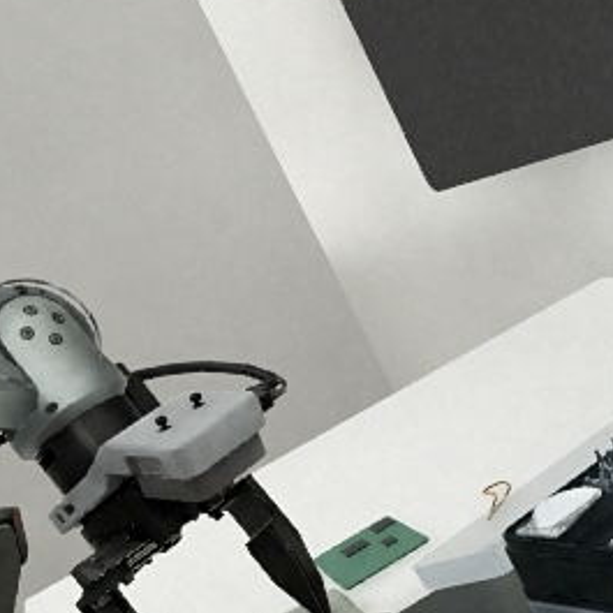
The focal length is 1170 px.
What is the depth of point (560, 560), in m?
0.45
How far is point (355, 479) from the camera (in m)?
0.84
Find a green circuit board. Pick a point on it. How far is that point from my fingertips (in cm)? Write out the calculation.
Where the fingertips would meet: at (485, 518), depth ~ 11.0 cm
Green circuit board: at (396, 540), depth ~ 66.1 cm
Ahead = object depth - fingertip depth = 66.1 - 11.0 = 55.1 cm
Right of the fingertips ~ -3.6 cm
Down from the fingertips ~ 7.2 cm
Straight-line distance = sqrt(ahead**2 + right**2 + down**2) = sqrt(55.1**2 + (-3.6)**2 + 7.2**2) = 55.7 cm
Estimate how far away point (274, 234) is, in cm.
197.1
